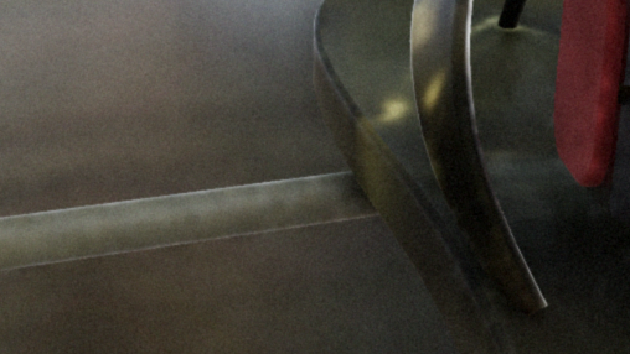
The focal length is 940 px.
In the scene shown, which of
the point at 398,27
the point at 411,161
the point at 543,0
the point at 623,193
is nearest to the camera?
the point at 623,193

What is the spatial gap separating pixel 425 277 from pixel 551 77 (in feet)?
0.270

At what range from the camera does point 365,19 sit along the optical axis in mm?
277

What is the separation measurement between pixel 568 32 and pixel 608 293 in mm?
44

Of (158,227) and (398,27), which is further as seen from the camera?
(398,27)

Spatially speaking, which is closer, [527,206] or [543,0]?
[527,206]

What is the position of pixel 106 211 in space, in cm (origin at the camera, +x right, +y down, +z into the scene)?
(-4.8, 0.8, 21.3)

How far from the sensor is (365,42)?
0.263m

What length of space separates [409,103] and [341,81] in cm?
2.1

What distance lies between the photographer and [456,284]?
0.545 ft

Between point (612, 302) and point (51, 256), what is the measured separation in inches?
4.76

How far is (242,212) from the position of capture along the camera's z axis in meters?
0.220

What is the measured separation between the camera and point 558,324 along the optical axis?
0.148 meters

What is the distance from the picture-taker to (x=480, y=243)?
0.509 ft

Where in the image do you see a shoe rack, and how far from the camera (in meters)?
(218, 213), 0.218 meters

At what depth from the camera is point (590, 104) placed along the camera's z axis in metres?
0.143

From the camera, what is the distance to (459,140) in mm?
157

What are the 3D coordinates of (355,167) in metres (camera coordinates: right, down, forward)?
(0.010, -0.002, 0.226)
